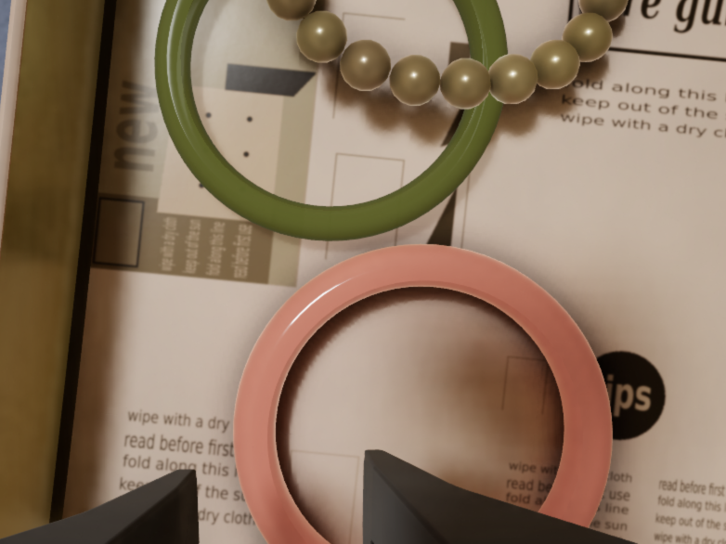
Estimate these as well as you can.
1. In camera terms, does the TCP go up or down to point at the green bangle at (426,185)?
Up.
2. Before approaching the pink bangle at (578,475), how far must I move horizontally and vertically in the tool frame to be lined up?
5.6 centimetres right, 1.9 centimetres down.
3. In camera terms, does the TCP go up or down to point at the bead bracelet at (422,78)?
Up.
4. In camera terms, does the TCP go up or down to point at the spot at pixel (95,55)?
Up.
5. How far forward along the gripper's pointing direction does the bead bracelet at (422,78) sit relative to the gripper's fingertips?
4.9 centimetres.
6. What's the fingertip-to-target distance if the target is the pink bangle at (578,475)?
7.1 centimetres.
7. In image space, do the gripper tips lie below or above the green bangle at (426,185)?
Below.
